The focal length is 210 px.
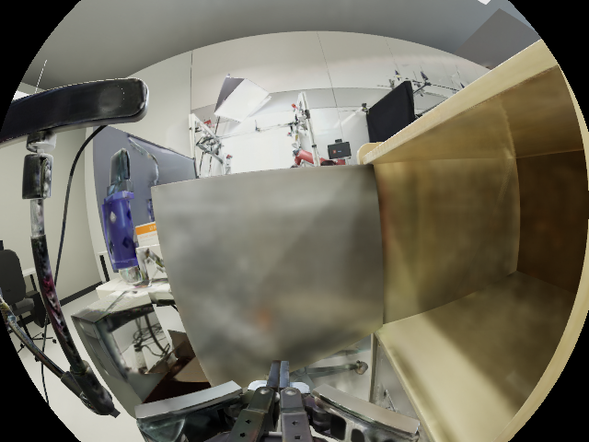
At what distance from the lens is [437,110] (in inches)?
3.76

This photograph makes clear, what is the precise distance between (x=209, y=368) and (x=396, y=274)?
279 mm

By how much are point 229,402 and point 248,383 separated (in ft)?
0.54

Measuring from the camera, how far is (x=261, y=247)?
20.4cm

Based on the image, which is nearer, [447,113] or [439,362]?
[447,113]

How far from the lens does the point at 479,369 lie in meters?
0.13

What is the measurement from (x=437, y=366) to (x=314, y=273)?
198 mm

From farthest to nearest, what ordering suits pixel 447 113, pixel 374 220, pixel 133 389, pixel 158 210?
pixel 133 389 > pixel 374 220 > pixel 158 210 > pixel 447 113

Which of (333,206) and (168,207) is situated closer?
(168,207)

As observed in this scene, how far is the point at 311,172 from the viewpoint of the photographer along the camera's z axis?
22.3 cm

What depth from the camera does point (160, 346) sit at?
484mm

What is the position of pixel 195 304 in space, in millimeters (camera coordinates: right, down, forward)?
(-95, 80, 178)

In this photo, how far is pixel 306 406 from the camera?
0.268 feet

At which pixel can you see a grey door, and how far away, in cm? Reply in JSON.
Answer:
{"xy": [299, 244], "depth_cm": 22.0}

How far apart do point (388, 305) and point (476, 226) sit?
210mm

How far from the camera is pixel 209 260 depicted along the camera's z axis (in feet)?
0.60

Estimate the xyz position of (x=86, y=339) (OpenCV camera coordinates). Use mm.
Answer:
(-567, 323, 310)

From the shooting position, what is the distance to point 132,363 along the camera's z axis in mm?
352
